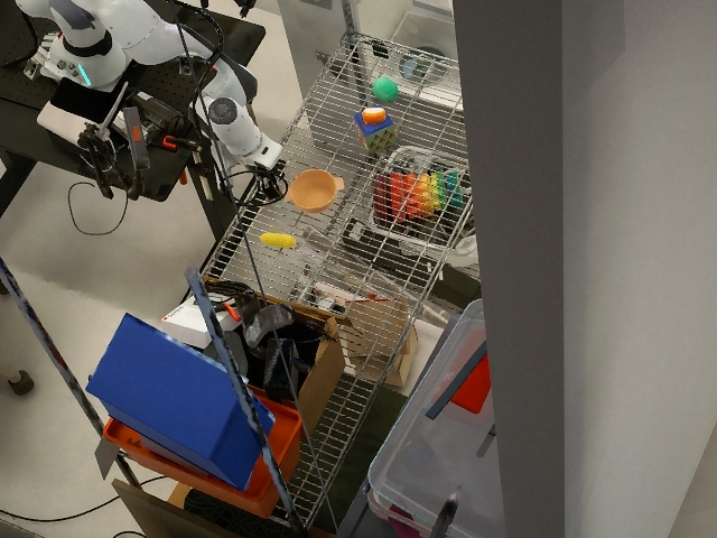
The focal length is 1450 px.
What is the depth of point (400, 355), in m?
3.782
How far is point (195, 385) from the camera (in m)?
2.907
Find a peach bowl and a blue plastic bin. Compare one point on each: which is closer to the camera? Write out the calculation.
Peach bowl: at (314, 186), depth ≈ 370.1 cm
Blue plastic bin: at (139, 377), depth ≈ 292.5 cm
Compare the depths: 292.5 < 370.1
Answer: blue plastic bin
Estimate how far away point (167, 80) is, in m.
3.886
